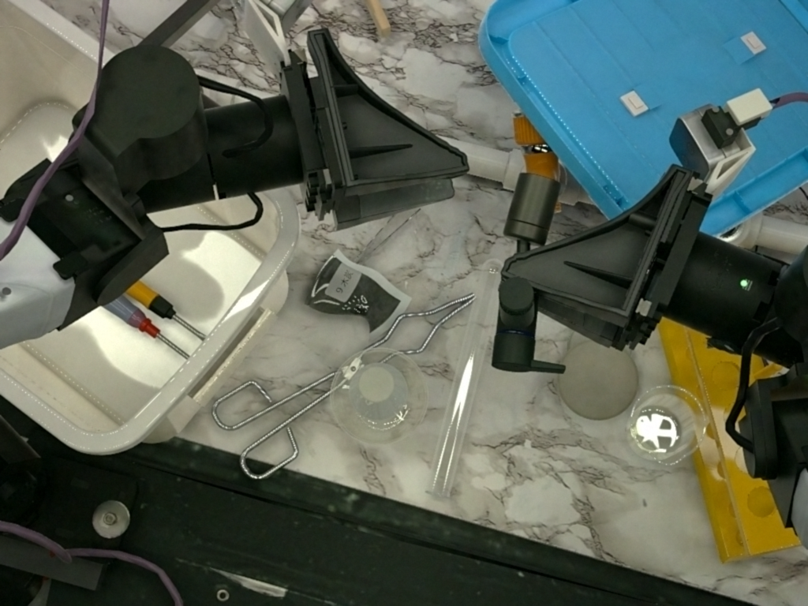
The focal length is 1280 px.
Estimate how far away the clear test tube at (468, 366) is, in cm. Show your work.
True size ≈ 19.9 cm
Edge pixels: (436, 496), (495, 258)
Apparent size = √((495 − 436)² + (496 − 258)²) = 245 px
Distance = focal length × true size / apparent size = 1280 × 19.9 / 245 = 104.0 cm
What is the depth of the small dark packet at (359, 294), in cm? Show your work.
True size ≈ 4.4 cm
Edge pixels: (348, 314), (374, 270)
Apparent size = √((374 − 348)² + (314 − 270)²) = 51 px
Distance = focal length × true size / apparent size = 1280 × 4.4 / 51 = 110.4 cm
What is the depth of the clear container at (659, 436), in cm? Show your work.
True size ≈ 6.0 cm
Edge pixels: (654, 460), (680, 387)
Apparent size = √((680 − 654)² + (460 − 387)²) = 77 px
Distance = focal length × true size / apparent size = 1280 × 6.0 / 77 = 99.7 cm
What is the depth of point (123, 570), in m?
1.021
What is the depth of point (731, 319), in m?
0.754
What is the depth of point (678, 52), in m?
1.020
